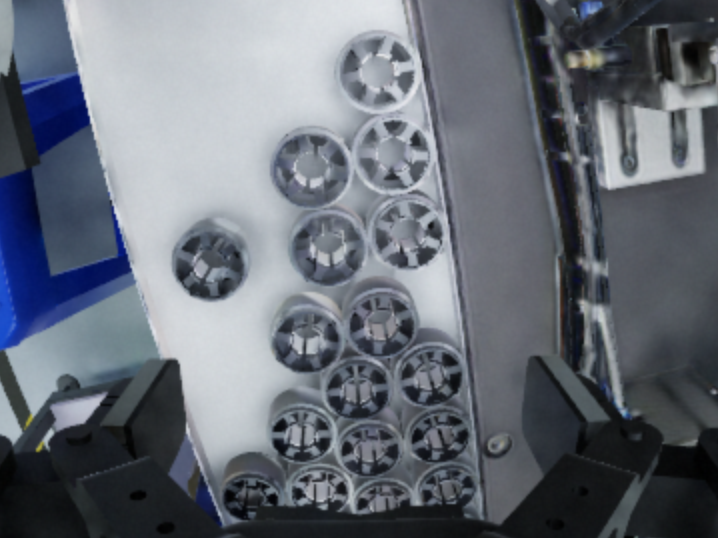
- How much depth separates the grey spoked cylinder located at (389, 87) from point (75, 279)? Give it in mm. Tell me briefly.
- Depth difference is 560 millimetres.
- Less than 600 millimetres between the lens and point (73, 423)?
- no
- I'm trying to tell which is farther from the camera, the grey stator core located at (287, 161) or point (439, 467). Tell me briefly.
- Point (439, 467), it's more distant.
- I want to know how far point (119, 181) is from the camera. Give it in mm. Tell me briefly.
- Its depth is about 278 millimetres.
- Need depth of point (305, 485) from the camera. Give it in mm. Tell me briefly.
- It's 311 millimetres away.
